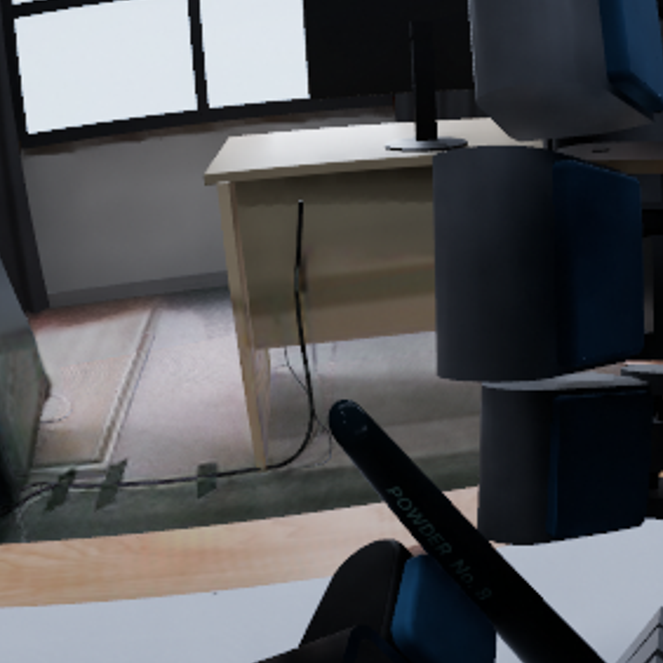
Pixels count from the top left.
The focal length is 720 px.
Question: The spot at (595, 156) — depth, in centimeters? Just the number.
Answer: 10.0

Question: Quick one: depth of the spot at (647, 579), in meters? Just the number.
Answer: 0.425

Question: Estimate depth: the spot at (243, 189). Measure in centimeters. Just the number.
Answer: 156.8

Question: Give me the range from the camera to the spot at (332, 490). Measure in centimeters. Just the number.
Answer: 169.1

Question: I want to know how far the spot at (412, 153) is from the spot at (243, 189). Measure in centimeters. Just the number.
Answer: 38.6

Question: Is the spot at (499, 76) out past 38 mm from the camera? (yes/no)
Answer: yes

